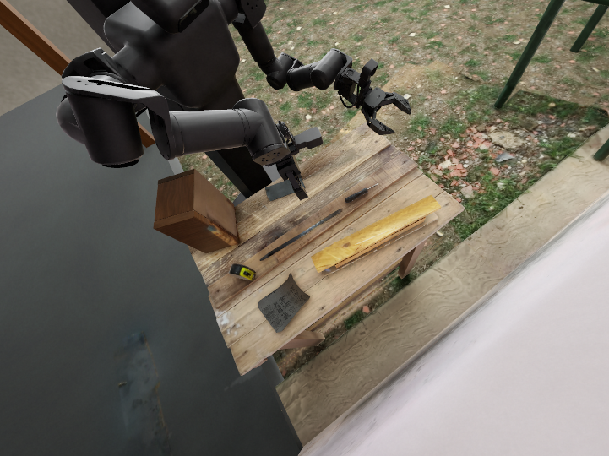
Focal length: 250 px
Q1. Is the brown wooden case small enough across to fit a 0.2 m opening?
A1. no

Q2. Length of the straight line joining the cream wooden board at <333, 269> and the yellow wooden plank at <339, 248>? Report lengths in m.
A2. 0.075 m

